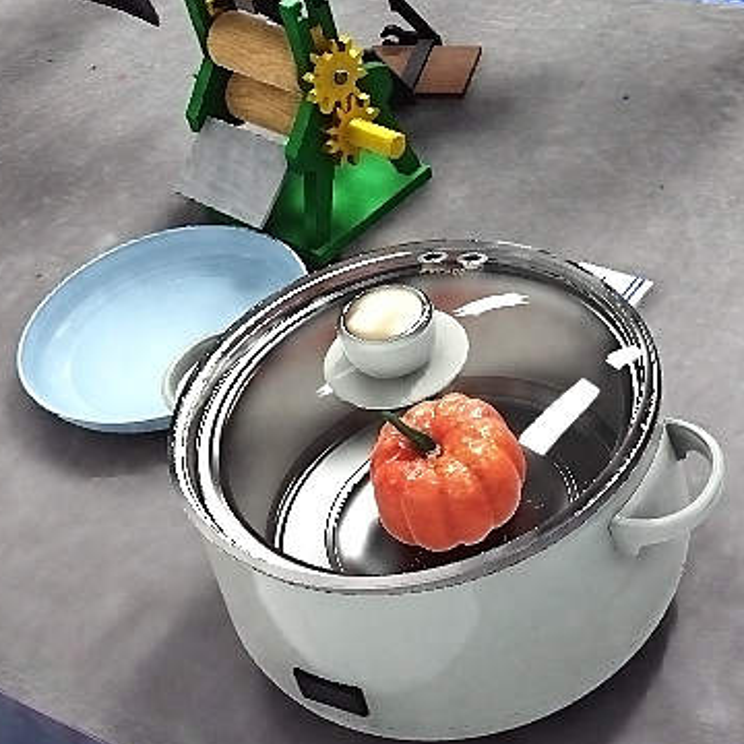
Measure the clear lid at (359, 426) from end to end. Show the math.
Real size: about 23.4 cm
Edges: (169, 474), (650, 354)
Size in the image = sqrt((650 - 169)^2 + (474 - 354)^2) = 496 px
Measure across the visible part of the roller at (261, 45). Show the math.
Real size: about 3.9 cm
Edges: (251, 76), (270, 21)
Size in the image = sqrt((270 - 251)^2 + (76 - 21)^2) = 58 px
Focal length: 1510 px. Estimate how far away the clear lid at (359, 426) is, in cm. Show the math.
Depth = focal length * real size / size in the image = 1510 * 23.4 / 496 = 71.2 cm
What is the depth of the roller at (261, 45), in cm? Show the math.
Depth = focal length * real size / size in the image = 1510 * 3.9 / 58 = 101.5 cm
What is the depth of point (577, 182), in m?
1.072
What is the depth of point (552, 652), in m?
0.694
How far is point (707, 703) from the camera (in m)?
0.741
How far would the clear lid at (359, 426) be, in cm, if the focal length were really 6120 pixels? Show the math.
Depth = focal length * real size / size in the image = 6120 * 23.4 / 496 = 288.7 cm
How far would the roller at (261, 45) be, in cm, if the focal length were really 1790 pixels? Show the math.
Depth = focal length * real size / size in the image = 1790 * 3.9 / 58 = 120.4 cm
